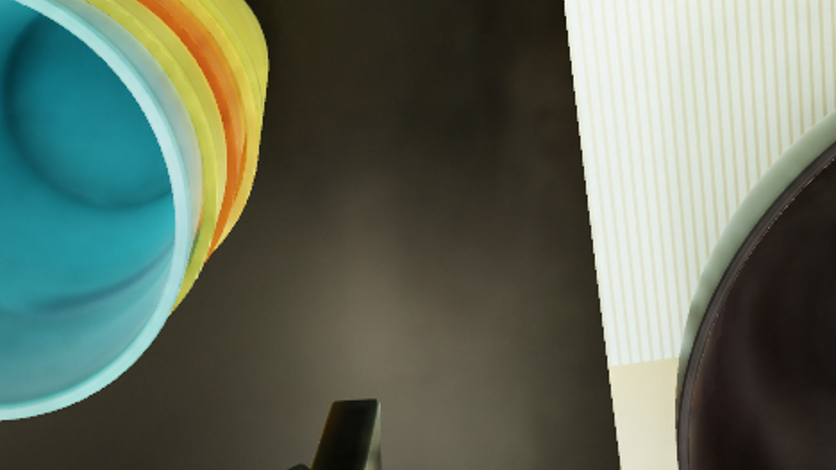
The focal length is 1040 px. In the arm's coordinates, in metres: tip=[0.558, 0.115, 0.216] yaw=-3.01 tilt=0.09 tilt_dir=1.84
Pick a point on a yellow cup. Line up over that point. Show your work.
Yellow cup: at (175, 50)
Where the gripper would land: (564, 162)
Offset right in the picture ≈ -0.082 m
Offset up in the picture ≈ 0.054 m
Picture right, in the arm's axes = (cos(yaw), sin(yaw)) = (cos(-3.01), sin(-3.01)) = (-0.991, -0.131)
Picture up, in the arm's axes = (-sin(yaw), cos(yaw)) = (0.131, -0.991)
Move = offset right * picture right + offset up * picture up = -0.082 * (-0.991, -0.131) + 0.054 * (0.131, -0.991) = (0.088, -0.043) m
Target = tip + move = (0.558, 0.115) + (0.088, -0.043) = (0.646, 0.072) m
Distance to move = sqrt(0.088^2 + (-0.043)^2) = 0.098 m
Lined up already (within 0.02 m)? 0.098 >= 0.02, so no
